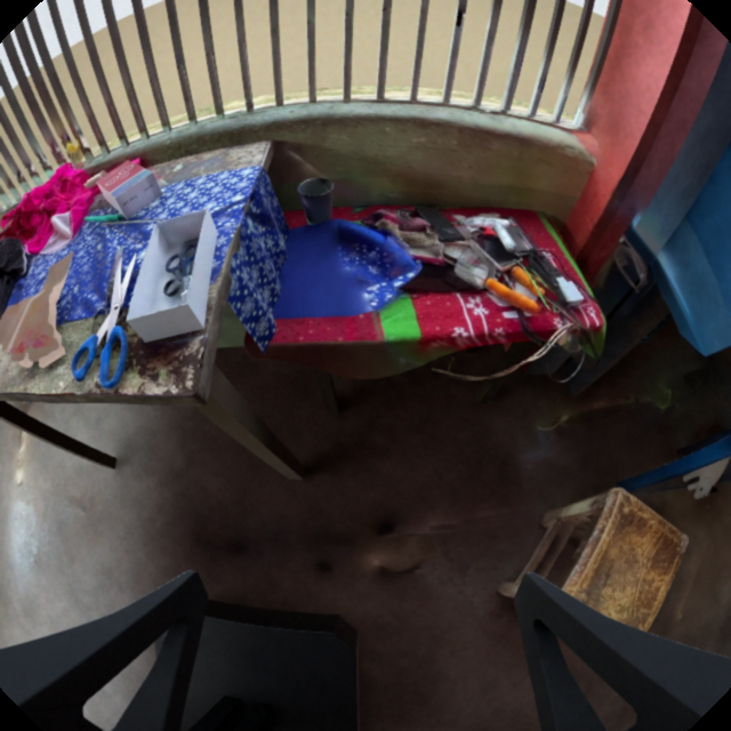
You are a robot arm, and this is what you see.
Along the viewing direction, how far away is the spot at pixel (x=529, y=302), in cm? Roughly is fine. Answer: 59
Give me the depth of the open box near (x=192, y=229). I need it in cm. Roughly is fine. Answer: 43
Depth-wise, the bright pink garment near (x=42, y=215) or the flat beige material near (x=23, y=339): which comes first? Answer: flat beige material
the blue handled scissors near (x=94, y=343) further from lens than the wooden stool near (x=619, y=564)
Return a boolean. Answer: false
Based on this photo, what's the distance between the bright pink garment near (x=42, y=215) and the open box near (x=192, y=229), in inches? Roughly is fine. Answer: 22
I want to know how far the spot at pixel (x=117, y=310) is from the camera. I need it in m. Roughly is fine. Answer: 0.37
